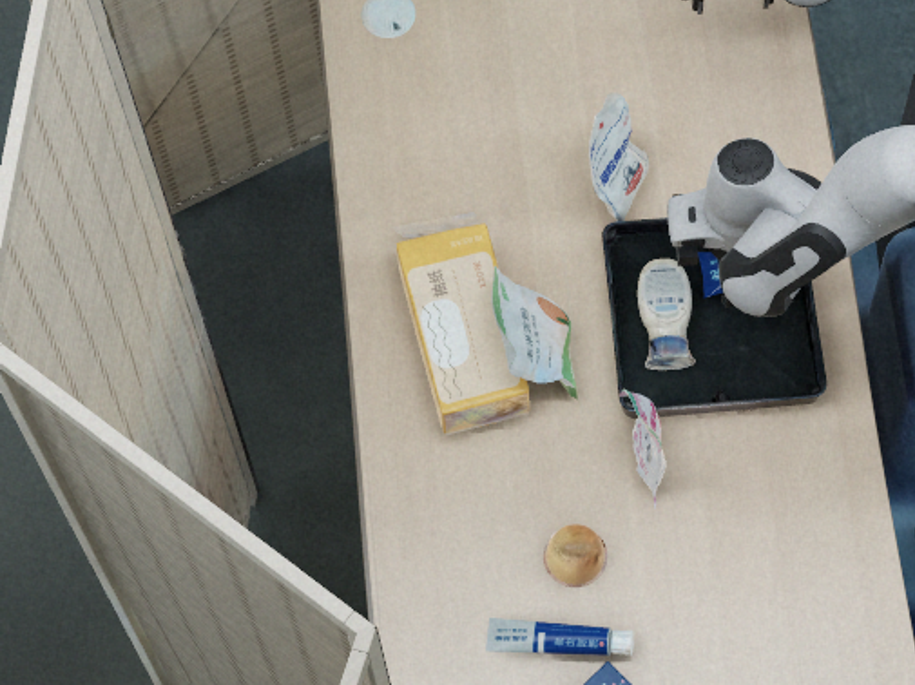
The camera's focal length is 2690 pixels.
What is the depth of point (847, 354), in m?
3.61
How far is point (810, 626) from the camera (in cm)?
344.9
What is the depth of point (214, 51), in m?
4.09
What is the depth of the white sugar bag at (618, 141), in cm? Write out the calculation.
Physical size ≈ 17.7 cm
Opposite edges: (618, 94), (618, 220)
Apparent size = 220 - 94 = 126 px
Depth = focal length * physical size / apparent size = 2690 * 17.7 / 126 = 377.9 cm
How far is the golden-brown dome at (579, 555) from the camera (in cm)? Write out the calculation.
Physical size ≈ 8.2 cm
Opposite edges: (543, 555), (606, 555)
Apparent size = 606 - 543 = 63 px
Depth = focal length * physical size / apparent size = 2690 * 8.2 / 63 = 350.1 cm
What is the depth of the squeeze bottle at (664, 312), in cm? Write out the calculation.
Physical size ≈ 15.1 cm
Opposite edges: (662, 259), (668, 369)
Apparent size = sqrt((668 - 662)^2 + (369 - 259)^2) = 110 px
Depth = focal length * physical size / apparent size = 2690 * 15.1 / 110 = 369.3 cm
